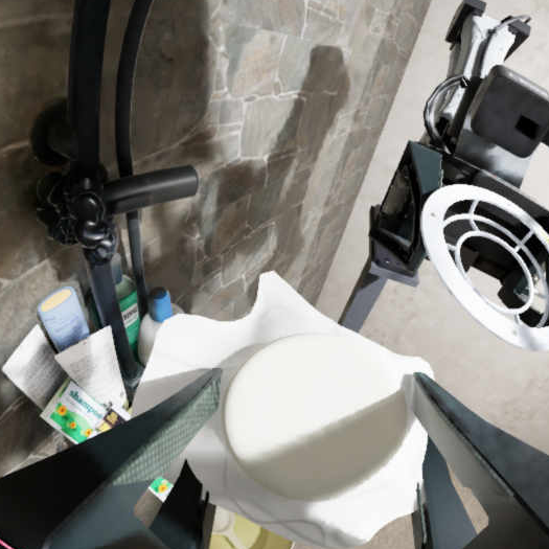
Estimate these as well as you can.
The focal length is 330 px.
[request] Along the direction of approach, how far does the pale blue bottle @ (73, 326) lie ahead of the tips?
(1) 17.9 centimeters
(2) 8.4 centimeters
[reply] (1)
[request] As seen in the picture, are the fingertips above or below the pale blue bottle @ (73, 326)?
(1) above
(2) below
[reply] (2)
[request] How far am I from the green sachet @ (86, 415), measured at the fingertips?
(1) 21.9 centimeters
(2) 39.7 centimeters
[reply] (2)
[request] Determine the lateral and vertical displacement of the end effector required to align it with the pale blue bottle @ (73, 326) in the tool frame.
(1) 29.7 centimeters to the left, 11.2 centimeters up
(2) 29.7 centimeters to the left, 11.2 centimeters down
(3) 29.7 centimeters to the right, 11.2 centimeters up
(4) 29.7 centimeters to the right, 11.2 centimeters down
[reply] (2)
